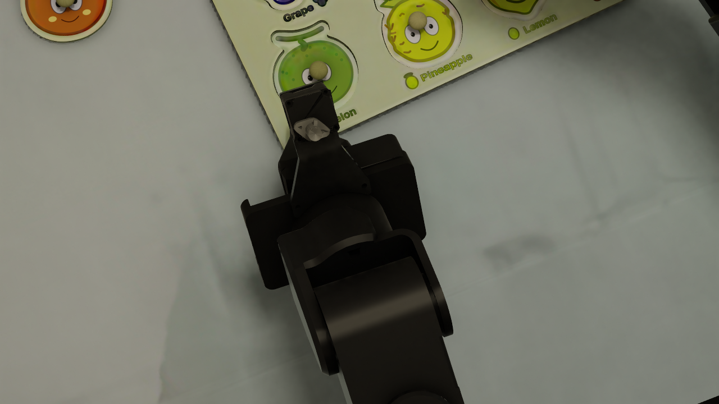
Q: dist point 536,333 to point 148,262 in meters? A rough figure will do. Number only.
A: 0.25
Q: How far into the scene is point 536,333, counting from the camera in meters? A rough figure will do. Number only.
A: 0.99
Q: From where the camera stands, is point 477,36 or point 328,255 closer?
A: point 328,255
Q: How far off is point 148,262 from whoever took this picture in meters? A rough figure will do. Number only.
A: 0.98
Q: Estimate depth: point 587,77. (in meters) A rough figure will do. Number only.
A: 1.01
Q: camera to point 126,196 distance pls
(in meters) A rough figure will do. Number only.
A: 0.99
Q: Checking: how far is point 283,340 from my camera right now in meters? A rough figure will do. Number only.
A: 0.98
